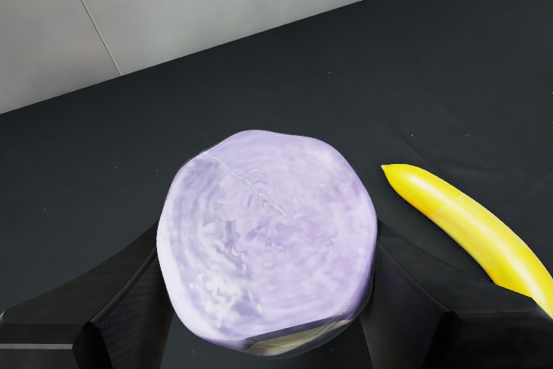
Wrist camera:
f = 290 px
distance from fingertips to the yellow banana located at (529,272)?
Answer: 221 millimeters
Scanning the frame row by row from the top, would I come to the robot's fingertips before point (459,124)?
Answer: no
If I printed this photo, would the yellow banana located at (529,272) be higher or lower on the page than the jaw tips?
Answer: lower
